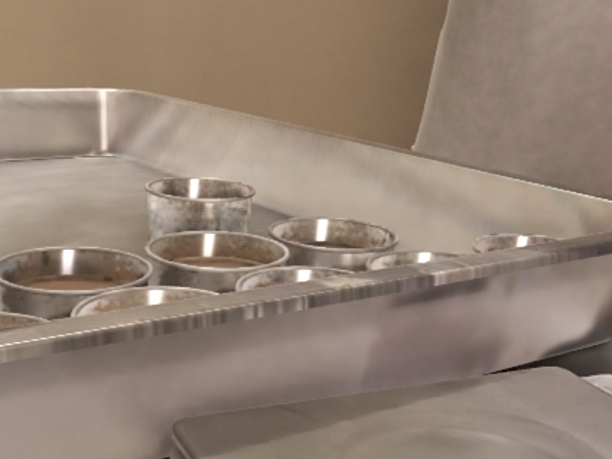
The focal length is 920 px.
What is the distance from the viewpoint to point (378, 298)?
8.46 inches

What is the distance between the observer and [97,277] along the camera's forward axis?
0.264m

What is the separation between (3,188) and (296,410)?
0.297 metres

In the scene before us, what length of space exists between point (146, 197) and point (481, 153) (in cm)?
16.5

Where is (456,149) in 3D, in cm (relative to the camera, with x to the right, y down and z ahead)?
(7.6, -4.0, 46.7)

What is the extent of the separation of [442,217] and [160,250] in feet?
0.413

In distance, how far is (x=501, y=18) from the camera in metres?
0.449

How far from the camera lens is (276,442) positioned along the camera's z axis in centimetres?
17.8

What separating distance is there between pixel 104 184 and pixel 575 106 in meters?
0.235

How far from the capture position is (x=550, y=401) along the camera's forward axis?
20.6cm

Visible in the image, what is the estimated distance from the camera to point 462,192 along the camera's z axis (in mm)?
353

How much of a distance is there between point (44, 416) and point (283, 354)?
55 millimetres

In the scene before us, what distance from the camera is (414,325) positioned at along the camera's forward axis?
0.227 m

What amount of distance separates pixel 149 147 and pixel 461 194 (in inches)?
9.15

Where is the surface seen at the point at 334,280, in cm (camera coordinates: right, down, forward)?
(0.6, 1.1, 20.0)

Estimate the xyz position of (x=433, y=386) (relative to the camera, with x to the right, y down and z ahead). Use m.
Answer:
(0.029, 0.036, 0.210)

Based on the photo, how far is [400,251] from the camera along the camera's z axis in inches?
11.16

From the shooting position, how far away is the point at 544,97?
0.443m
